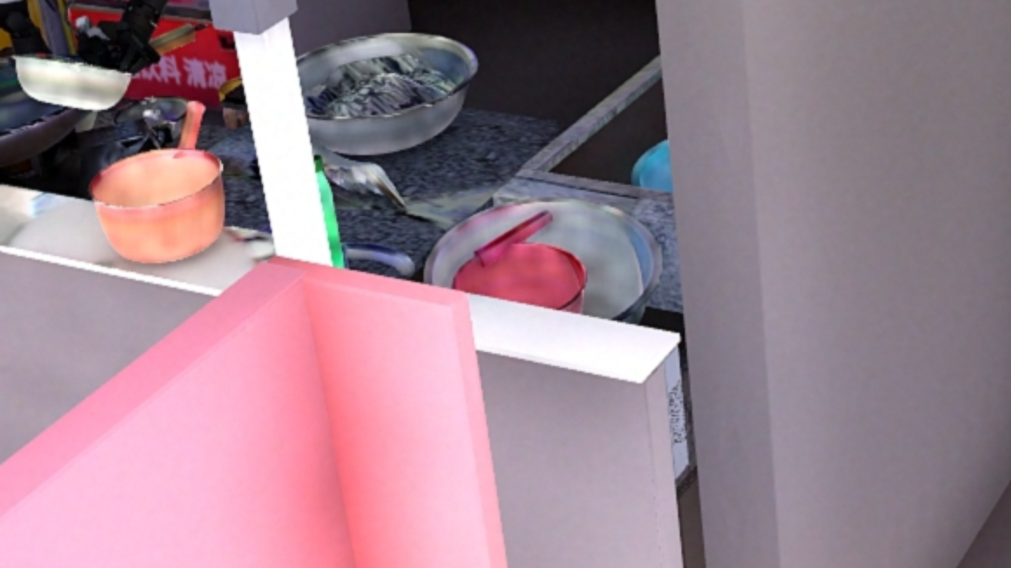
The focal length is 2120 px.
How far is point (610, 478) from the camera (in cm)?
282.5
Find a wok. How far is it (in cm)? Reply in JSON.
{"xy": [56, 129], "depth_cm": 352.2}
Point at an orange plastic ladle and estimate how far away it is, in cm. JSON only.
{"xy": [173, 208], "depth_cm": 305.3}
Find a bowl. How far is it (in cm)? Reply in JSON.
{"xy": [98, 82], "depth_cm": 326.5}
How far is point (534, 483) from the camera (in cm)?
290.4
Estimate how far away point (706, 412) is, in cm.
283.5
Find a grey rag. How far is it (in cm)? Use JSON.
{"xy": [372, 178], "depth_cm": 335.4}
